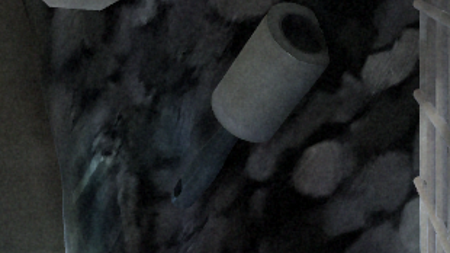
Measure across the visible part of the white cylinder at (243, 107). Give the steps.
True span ≈ 5.9 cm
Edge pixels: (215, 88), (275, 130)
Span in the image = sqrt((275 - 215)^2 + (130 - 88)^2) = 73 px
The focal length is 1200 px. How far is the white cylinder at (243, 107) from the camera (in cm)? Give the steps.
Distance = focal length * true span / span in the image = 1200 * 5.9 / 73 = 97.0 cm
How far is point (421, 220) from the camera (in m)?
0.37
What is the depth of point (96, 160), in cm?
124.0
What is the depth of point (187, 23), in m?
1.09
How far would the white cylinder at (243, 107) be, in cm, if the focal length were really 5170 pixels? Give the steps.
Distance = focal length * true span / span in the image = 5170 * 5.9 / 73 = 417.8 cm
